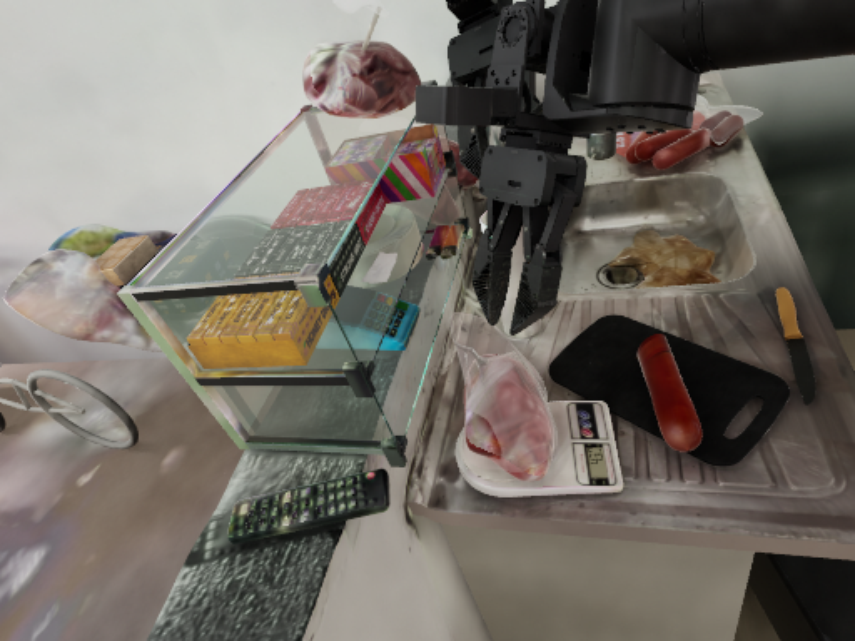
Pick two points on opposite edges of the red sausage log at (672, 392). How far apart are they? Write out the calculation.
Actual size ≈ 4.5 cm
Endpoints: (651, 400), (686, 387)
Size in the image = √((686 - 651)² + (400 - 387)²) = 37 px
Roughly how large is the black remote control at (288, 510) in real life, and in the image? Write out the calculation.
Actual size ≈ 16.8 cm
Endpoints: (229, 524), (388, 488)
Size in the image = √((388 - 229)² + (524 - 488)²) = 163 px
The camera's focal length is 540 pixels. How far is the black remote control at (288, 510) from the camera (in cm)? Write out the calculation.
Distance = focal length × actual size / size in the image = 540 × 16.8 / 163 = 55.7 cm
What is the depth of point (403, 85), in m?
0.646
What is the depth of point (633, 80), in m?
0.370
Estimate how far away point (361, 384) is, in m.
0.495
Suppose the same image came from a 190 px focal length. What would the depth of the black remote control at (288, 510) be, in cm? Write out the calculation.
Distance = focal length × actual size / size in the image = 190 × 16.8 / 163 = 19.6 cm
